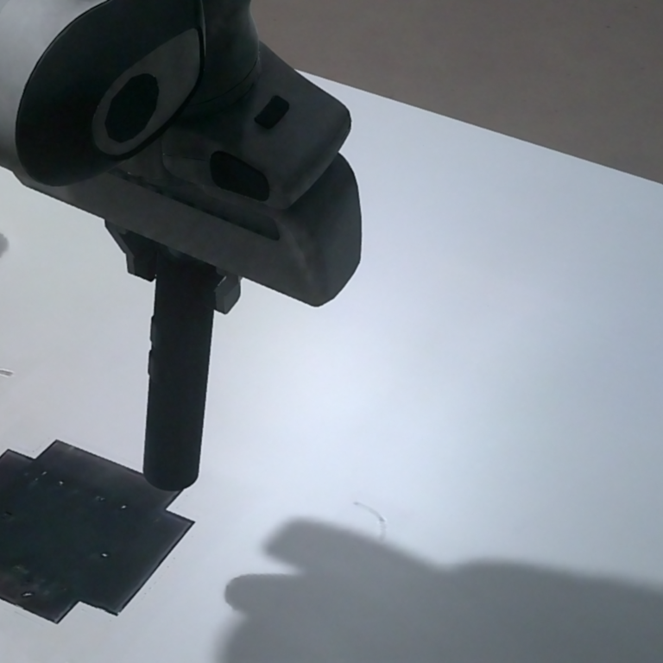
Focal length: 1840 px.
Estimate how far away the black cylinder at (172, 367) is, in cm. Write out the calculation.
True size ≈ 3.5 cm
Endpoints: (147, 365), (208, 371)
Size in pixels = √((208 - 147)² + (371 - 365)²) = 61 px
Depth = focal length × true size / size in pixels = 1840 × 3.5 / 61 = 105.6 cm
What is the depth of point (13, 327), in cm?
139.4
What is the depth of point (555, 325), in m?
1.437
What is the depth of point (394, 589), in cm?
119.3
